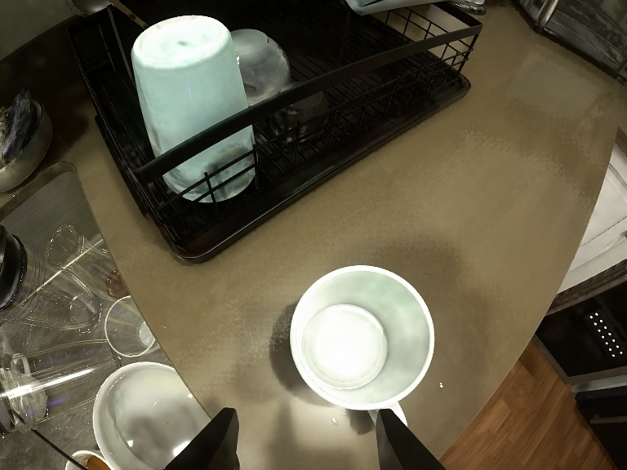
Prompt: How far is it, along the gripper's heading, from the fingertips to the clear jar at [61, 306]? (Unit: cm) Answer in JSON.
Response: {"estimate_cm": 19.1}

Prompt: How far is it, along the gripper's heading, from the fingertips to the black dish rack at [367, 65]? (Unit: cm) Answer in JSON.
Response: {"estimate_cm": 19.4}

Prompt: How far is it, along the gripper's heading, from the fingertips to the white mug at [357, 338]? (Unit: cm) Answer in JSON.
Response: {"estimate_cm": 13.6}

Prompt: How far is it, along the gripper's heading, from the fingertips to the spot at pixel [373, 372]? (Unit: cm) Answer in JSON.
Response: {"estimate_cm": 11.7}

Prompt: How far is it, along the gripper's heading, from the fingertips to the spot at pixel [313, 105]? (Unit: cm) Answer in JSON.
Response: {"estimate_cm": 22.3}

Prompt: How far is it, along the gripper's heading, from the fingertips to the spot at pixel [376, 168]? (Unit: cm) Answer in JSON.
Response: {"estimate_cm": 26.1}

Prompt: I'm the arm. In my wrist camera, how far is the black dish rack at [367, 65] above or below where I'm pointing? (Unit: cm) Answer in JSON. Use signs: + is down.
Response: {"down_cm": -15.2}

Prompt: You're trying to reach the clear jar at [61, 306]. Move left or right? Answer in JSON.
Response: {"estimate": "left"}

